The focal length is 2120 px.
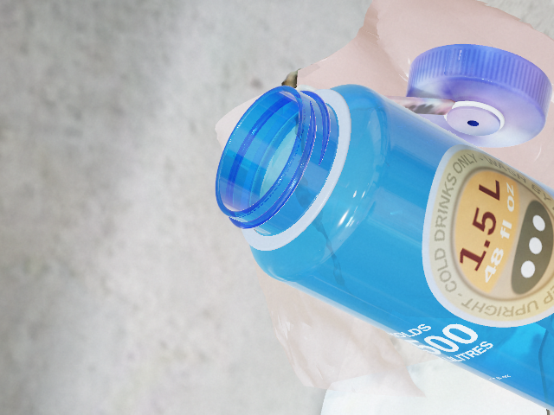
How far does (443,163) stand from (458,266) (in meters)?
0.04

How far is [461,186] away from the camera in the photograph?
89.9 cm

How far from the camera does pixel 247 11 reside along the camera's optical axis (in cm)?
130.0

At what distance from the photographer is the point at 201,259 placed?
125.7 cm

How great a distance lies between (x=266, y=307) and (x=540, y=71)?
328 millimetres

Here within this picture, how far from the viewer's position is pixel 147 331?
1230 mm

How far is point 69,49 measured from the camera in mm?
1226

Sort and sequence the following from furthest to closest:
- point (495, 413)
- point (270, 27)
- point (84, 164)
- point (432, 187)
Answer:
point (270, 27) → point (84, 164) → point (495, 413) → point (432, 187)

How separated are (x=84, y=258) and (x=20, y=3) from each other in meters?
0.15

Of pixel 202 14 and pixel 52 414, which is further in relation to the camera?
pixel 202 14

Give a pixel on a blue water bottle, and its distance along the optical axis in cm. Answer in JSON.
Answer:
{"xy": [533, 263], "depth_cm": 91.6}

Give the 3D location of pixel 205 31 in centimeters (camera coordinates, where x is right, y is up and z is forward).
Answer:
(-4.3, 10.6, 128.1)

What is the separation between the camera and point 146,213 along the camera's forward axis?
1.24 metres

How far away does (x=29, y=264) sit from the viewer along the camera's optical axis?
119.3cm

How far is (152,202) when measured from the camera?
1.24 metres

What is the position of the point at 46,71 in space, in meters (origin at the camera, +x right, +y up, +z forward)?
(-0.132, 0.078, 1.216)

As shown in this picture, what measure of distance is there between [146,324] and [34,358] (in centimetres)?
7.6

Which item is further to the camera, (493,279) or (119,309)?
(119,309)
